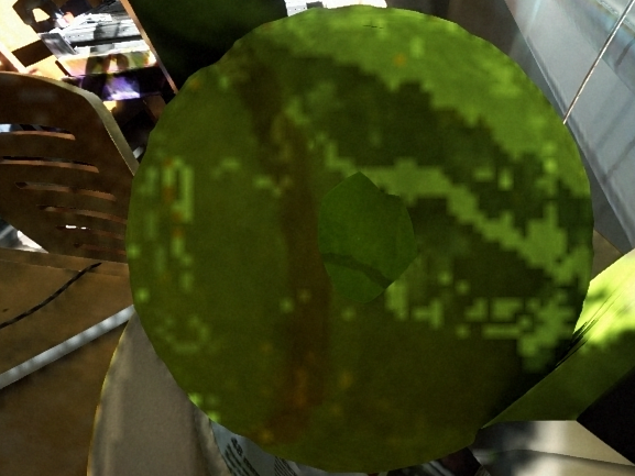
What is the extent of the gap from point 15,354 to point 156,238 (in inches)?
9.55

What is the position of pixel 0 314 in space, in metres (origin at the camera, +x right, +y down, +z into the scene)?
(-0.201, 0.051, 0.215)

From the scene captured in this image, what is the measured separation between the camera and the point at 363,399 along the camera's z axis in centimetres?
1.9

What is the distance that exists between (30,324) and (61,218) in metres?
0.389

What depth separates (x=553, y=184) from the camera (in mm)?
19

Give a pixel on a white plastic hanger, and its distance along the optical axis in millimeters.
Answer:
(69, 344), 182 millimeters

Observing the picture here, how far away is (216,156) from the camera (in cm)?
2.1

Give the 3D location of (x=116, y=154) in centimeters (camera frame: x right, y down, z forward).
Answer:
(-19.7, -8.4, 31.7)

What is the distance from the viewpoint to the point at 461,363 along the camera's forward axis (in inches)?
0.70

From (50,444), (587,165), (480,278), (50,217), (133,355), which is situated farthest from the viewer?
(50,217)

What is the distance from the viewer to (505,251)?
1.7cm

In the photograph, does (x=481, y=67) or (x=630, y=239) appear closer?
(x=481, y=67)

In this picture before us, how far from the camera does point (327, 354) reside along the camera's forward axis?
0.019m

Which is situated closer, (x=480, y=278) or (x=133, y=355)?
(x=480, y=278)

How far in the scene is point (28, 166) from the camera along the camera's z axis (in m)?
0.450

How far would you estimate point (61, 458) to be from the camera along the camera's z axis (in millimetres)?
150

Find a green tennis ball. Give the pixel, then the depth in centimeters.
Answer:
(282,270), 1.9 centimeters

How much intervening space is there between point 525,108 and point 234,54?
0.026 metres

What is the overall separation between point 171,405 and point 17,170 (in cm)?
57.7
